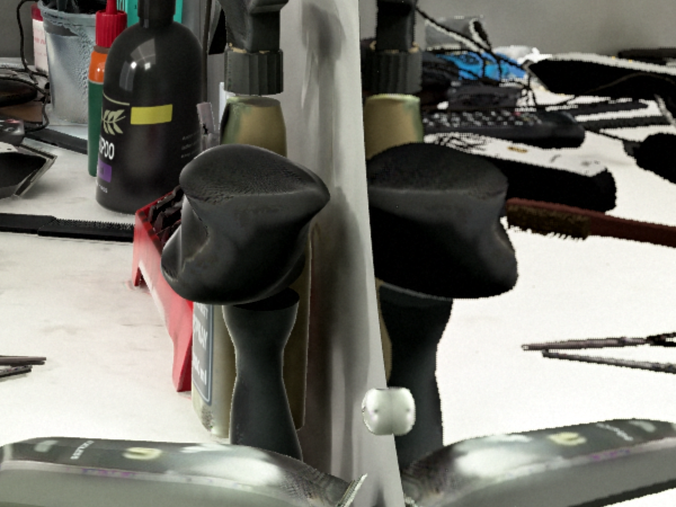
(1) Need depth of the point at [428, 415] from the camera. Use cm. Roughly is fine.
Solution: 91
(2) Could you estimate how far the point at [233, 335] is from the camera, in cm? Roughly is fine.
Solution: 111
(3) What's the camera depth reading for the black neck duster located at [232, 264], in cm? Roughly is fine.
Solution: 105
(4) Which of the point at [186, 358] and the point at [154, 491] is at the greater distance from the camera?
Solution: point at [186, 358]
(5) Need to know if the point at [344, 130] is further from the camera than the point at [133, 302]. Write 1 for yes and 0 for no.
Solution: 0
(6) distance camera the grey clipper located at [157, 490]
Use cm. Roughly is fine.
Solution: 103
